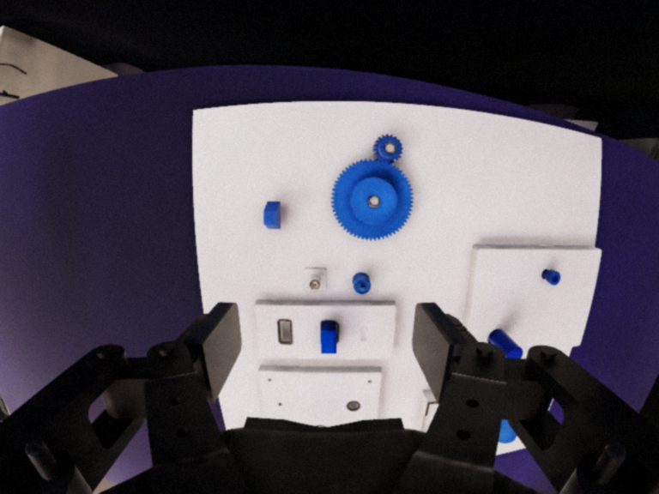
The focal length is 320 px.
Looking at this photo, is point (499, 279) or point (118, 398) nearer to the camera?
point (118, 398)

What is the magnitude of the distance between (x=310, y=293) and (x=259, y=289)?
0.042 m

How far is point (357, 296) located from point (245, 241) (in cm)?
10.1

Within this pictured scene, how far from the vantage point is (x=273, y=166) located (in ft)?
0.774

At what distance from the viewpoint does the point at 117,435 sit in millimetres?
62

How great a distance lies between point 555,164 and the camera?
23.0 cm

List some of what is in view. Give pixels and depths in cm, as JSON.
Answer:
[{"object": "blue rectangular block", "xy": [330, 340], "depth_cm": 23.8}, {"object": "small blue block", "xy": [269, 222], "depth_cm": 21.9}]

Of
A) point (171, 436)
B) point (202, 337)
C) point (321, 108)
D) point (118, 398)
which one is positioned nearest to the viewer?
point (171, 436)

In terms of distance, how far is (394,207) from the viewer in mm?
222

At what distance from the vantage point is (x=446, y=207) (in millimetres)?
241

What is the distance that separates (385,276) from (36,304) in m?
0.421

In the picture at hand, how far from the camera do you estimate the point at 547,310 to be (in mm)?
245

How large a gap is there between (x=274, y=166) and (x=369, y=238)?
0.092m

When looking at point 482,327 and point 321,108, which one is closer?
point 321,108

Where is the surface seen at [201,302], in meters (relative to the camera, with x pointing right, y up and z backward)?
(-0.116, -0.050, -0.267)

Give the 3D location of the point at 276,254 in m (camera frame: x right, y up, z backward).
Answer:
(-0.042, -0.006, -0.250)

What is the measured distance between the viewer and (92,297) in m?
0.270

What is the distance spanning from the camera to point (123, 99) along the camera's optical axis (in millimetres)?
228
